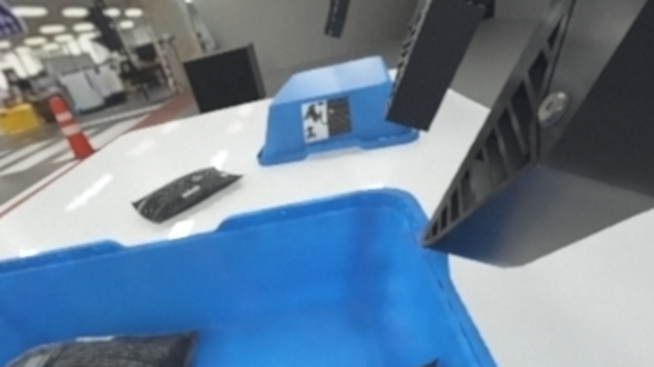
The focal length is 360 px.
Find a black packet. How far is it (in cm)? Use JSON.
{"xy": [157, 207], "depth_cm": 43.5}
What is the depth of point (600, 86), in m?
0.05
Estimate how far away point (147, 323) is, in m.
0.25
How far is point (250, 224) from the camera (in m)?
0.23
